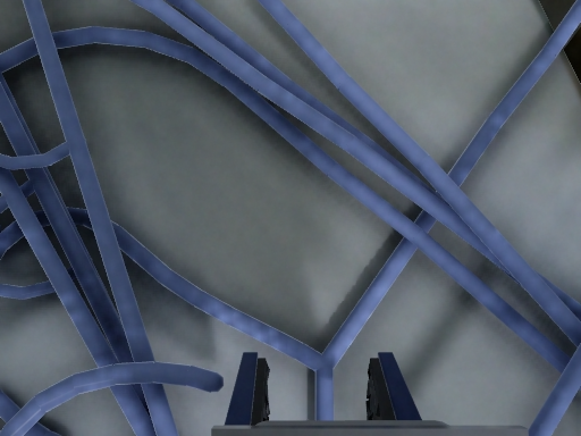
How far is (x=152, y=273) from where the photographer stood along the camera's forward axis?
20.3cm

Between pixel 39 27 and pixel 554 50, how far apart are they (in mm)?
165

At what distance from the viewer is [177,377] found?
17.0 cm

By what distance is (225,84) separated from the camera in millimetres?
216

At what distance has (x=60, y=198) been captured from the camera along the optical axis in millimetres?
206

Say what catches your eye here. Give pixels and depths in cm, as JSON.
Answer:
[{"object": "blue hanger", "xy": [142, 259], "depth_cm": 20.4}]

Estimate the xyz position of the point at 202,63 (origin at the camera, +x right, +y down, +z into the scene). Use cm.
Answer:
(-2.8, -5.0, 21.7)

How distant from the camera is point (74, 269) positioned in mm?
194

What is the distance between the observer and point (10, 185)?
0.638 ft

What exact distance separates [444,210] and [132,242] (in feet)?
0.31

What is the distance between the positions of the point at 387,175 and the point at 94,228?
0.09 metres

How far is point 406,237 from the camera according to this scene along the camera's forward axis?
203 millimetres

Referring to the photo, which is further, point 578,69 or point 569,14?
point 578,69

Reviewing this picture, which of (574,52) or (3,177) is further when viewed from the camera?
(574,52)

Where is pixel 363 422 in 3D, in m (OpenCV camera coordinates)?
(0.008, 0.022, 0.072)

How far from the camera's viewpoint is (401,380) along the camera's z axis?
15.1 centimetres

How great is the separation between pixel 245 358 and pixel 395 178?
7.0cm

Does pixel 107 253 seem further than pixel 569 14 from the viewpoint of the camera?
No
